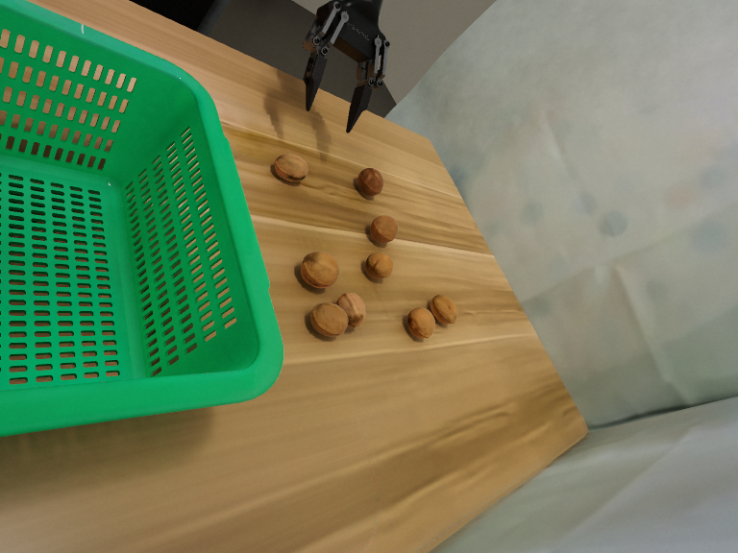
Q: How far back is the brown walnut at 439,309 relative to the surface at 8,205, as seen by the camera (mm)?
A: Close to 258 millimetres.
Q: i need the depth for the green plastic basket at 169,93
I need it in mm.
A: Somewhere near 321 millimetres.
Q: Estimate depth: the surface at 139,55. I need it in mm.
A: Its depth is about 300 millimetres.
